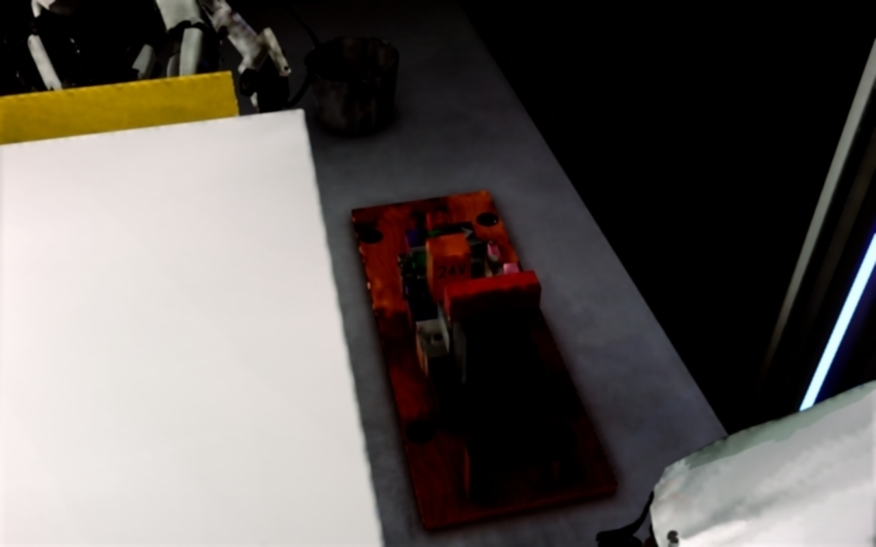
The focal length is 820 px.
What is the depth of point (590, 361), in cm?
59.2
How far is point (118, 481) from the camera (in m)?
0.23
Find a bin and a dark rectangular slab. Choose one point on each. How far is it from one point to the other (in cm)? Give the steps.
Bin: at (349, 88), depth ~ 77.2 cm
Dark rectangular slab: at (537, 446), depth ~ 47.3 cm
Gap across the image ~ 30.8 cm
Depth gap = 77.2 - 47.3 = 29.9 cm
Total distance = sqrt(gap across the image**2 + depth gap**2) = sqrt(30.8**2 + 29.9**2) = 42.9 cm
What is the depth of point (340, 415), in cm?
24.9
